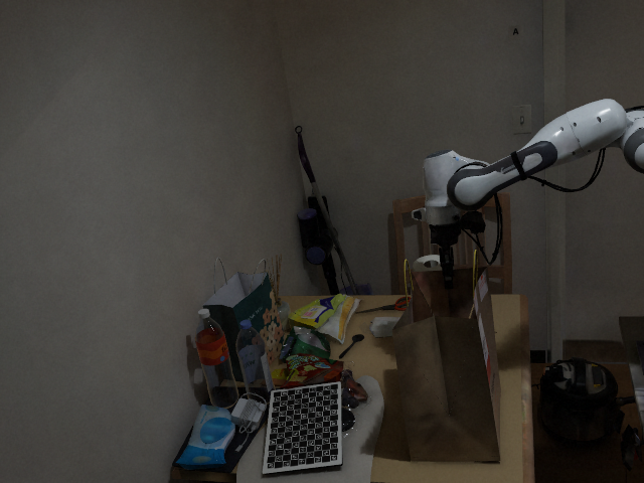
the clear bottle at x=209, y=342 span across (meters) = 0.08
